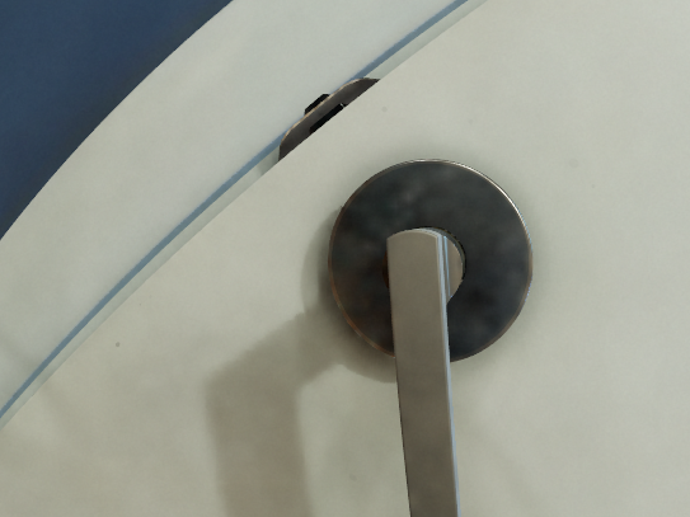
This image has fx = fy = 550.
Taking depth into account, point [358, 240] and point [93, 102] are 0.148 m apart.
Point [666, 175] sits 0.164 m from the camera.
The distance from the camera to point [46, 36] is 0.236 m.
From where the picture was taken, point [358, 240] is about 0.176 m away.
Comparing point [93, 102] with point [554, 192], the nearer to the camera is point [554, 192].
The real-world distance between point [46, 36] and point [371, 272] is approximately 0.207 m.
